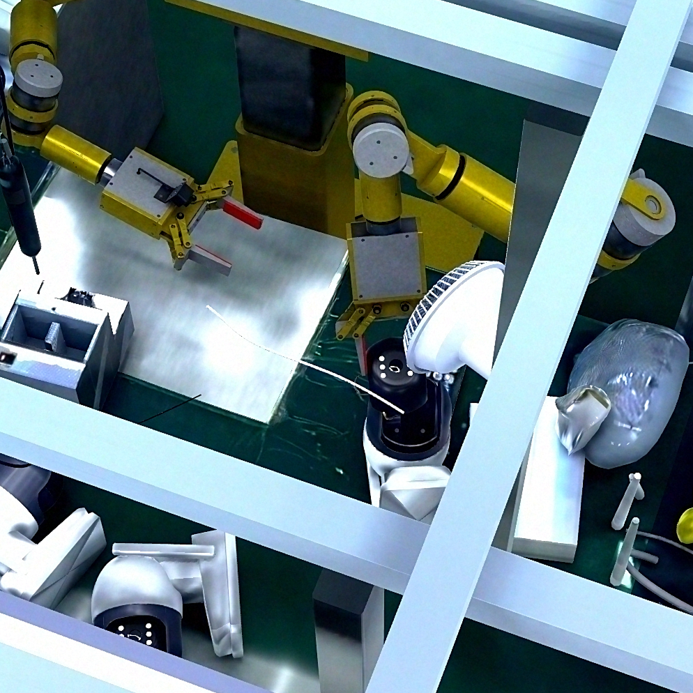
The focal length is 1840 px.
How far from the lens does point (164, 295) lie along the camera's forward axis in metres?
2.633

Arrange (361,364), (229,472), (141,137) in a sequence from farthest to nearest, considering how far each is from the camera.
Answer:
(141,137) > (361,364) > (229,472)

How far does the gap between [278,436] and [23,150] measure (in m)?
0.621

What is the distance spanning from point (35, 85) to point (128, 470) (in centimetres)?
125.2

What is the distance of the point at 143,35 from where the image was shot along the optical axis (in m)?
3.466

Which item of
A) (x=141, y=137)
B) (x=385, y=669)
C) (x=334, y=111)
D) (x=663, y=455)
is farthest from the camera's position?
(x=141, y=137)

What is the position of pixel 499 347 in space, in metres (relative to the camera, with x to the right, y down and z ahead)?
(0.152, 0.001, 1.827)

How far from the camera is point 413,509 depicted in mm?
2349

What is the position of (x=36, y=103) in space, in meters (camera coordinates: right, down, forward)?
(-0.414, -0.324, 2.460)

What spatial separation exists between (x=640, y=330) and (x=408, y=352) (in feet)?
1.806

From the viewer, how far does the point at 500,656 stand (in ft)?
7.764

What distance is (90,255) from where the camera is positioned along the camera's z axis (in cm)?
266.8

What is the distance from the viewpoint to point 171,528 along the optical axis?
8.071 ft

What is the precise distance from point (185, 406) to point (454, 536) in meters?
1.348

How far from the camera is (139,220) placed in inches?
97.66

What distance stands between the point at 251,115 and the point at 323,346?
363mm

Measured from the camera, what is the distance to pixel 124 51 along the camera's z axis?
3397 millimetres

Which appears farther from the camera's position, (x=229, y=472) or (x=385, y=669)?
(x=229, y=472)

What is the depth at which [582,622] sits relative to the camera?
4.055ft

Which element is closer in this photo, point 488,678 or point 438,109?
point 488,678

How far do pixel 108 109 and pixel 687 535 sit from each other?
1534mm

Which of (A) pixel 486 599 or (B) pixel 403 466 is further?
(B) pixel 403 466

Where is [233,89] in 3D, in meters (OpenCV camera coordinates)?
(-0.231, -0.523, 3.751)
